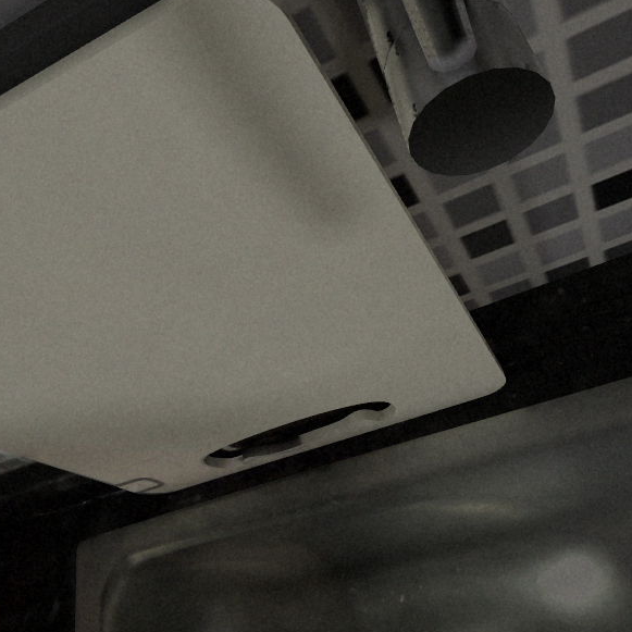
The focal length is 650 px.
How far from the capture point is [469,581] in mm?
517

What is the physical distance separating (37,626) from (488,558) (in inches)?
13.69

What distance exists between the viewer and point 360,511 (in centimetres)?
47.1

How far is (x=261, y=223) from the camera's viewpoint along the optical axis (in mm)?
245

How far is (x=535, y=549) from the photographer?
0.502 m

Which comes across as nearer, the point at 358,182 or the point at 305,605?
the point at 358,182

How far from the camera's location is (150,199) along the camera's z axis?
0.224m

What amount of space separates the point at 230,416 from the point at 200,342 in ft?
0.309

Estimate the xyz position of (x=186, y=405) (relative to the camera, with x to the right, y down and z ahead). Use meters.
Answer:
(-0.074, 0.050, 0.373)

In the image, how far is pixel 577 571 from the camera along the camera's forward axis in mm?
492

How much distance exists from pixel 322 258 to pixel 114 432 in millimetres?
196

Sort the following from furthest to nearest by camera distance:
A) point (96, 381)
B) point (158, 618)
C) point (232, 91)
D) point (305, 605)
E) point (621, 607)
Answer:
point (305, 605) > point (158, 618) > point (621, 607) > point (96, 381) > point (232, 91)

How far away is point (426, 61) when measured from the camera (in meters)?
0.117

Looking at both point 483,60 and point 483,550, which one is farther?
point 483,550

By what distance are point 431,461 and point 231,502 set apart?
0.488 ft

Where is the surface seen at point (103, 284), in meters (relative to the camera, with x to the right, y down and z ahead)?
(-0.087, -0.013, 0.262)

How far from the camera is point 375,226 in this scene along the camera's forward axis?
258 millimetres
